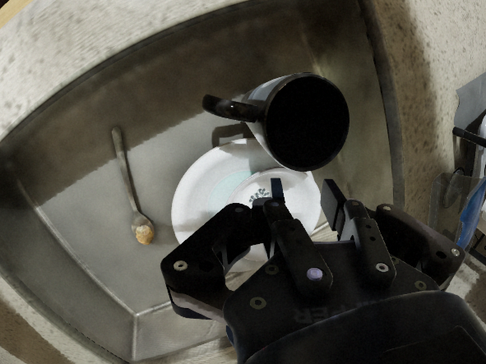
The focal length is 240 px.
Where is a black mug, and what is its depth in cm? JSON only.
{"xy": [283, 125], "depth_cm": 31.3}
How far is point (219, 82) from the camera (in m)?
0.318
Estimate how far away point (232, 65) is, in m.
0.313
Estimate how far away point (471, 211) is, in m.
0.224
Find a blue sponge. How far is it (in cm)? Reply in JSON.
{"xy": [471, 216], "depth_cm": 22.7}
